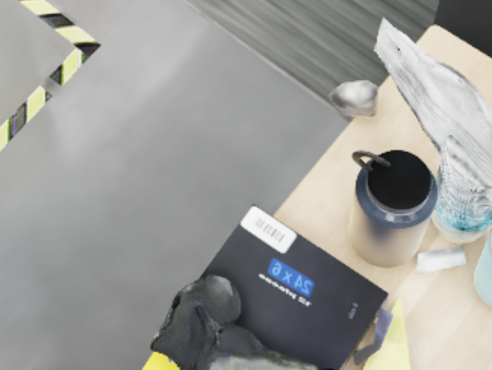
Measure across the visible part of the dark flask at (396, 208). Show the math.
Physical size ≈ 9.2 cm
Edges: (351, 207), (432, 210)
Size in the image = √((432 − 351)² + (210 − 207)²) = 81 px
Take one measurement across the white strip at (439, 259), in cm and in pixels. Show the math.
Physical size ≈ 5.9 cm
Edges: (416, 264), (464, 254)
Size in the image = √((464 − 416)² + (264 − 254)²) = 49 px
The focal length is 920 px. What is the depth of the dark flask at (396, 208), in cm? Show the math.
Distance = focal length × physical size / size in the image = 920 × 9.2 / 81 = 104.5 cm
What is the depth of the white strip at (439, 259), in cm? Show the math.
Distance = focal length × physical size / size in the image = 920 × 5.9 / 49 = 110.8 cm
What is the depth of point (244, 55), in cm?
243.4
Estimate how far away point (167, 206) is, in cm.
227.1
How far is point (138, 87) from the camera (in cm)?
242.6
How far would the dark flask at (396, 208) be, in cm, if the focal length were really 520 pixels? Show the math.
Distance = focal length × physical size / size in the image = 520 × 9.2 / 81 = 59.1 cm
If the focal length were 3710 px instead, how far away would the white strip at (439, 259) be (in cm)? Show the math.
Distance = focal length × physical size / size in the image = 3710 × 5.9 / 49 = 446.7 cm
